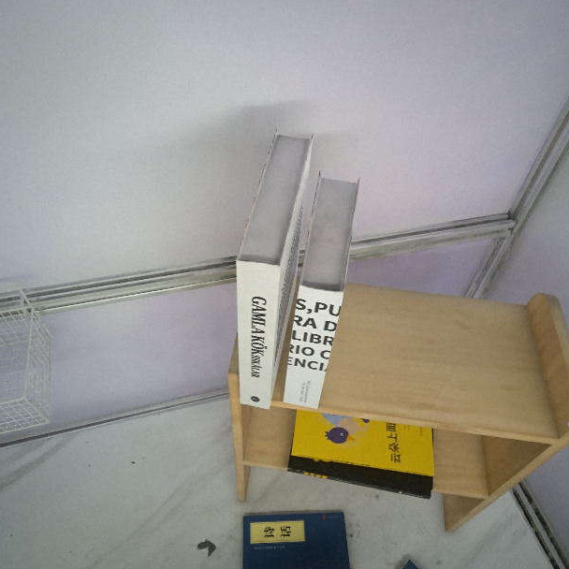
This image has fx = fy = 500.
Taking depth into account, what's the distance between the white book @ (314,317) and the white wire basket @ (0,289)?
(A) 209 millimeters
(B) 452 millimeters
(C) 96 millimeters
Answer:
B
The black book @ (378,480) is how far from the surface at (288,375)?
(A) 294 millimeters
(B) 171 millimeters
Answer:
A
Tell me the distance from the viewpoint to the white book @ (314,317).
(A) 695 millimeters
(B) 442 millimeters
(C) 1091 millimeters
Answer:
B
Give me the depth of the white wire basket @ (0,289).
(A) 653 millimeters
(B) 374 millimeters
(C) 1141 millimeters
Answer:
A
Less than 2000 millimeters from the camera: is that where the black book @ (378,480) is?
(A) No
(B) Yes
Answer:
B
